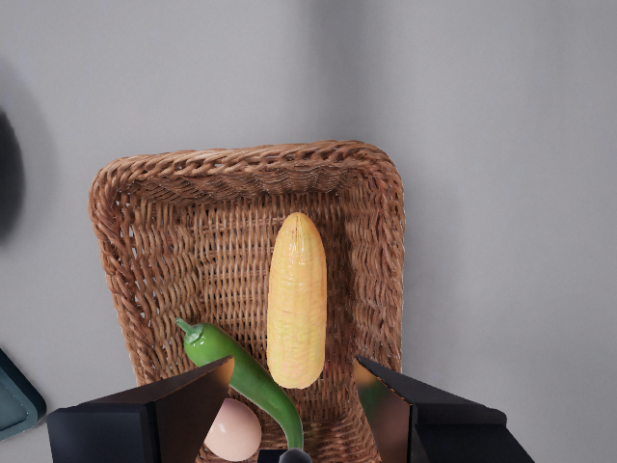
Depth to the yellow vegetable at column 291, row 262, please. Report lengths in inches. The depth is 7.9 in.
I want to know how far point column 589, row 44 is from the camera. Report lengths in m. 0.218 m.
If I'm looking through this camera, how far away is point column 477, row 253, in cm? Maybe 25.9 cm.
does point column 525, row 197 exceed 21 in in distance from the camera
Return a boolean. false
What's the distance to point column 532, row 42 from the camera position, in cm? It's 21.8 cm away.
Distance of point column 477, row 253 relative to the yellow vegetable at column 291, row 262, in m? Approximately 0.169 m.
